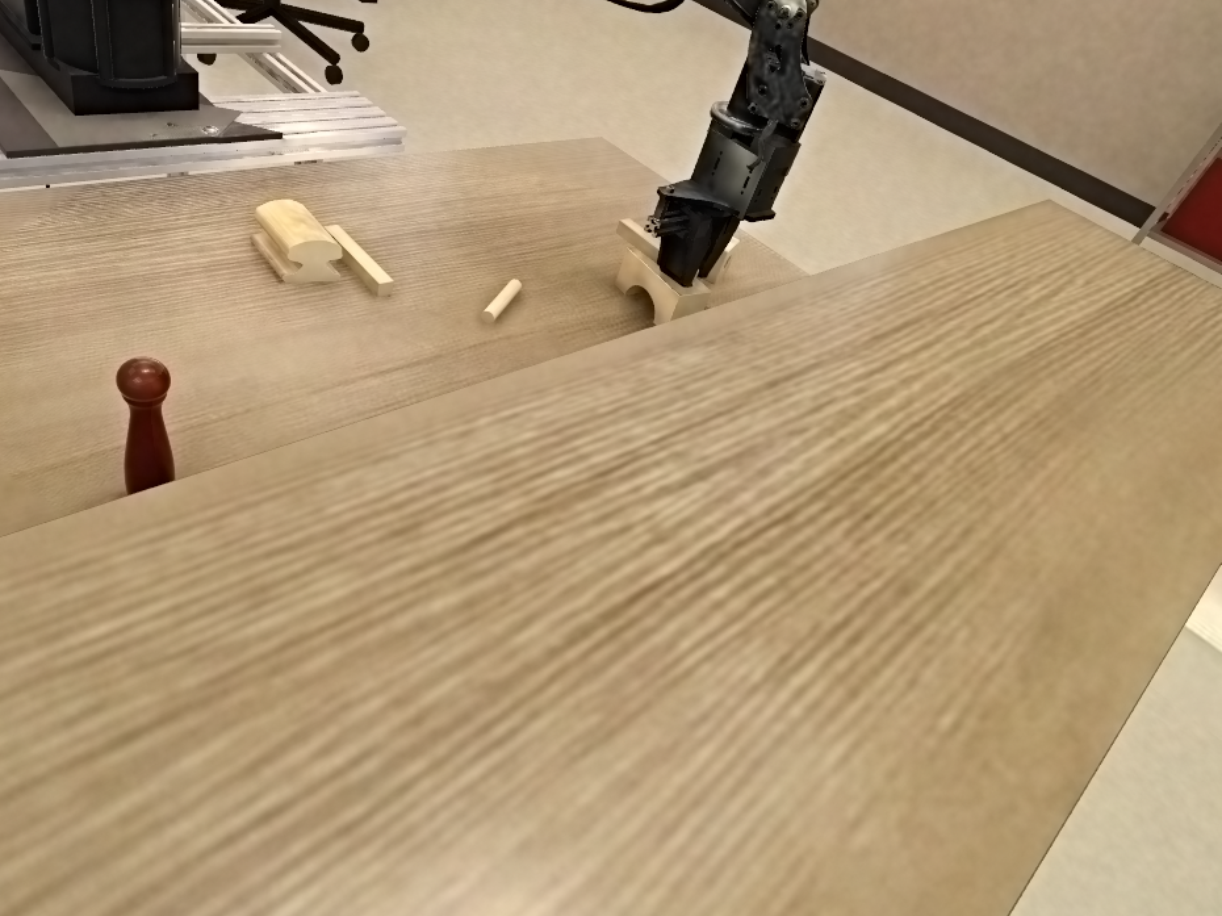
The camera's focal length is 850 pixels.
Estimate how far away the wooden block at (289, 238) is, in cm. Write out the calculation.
Physical size ≈ 6.0 cm
Endpoints: (260, 206), (328, 281)
Size in pixels = √((328 − 260)² + (281 − 206)²) = 101 px
Depth = focal length × physical size / size in pixels = 850 × 6.0 / 101 = 50.5 cm
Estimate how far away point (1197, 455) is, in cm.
33.5
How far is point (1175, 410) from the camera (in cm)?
36.1
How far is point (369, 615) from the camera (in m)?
0.18
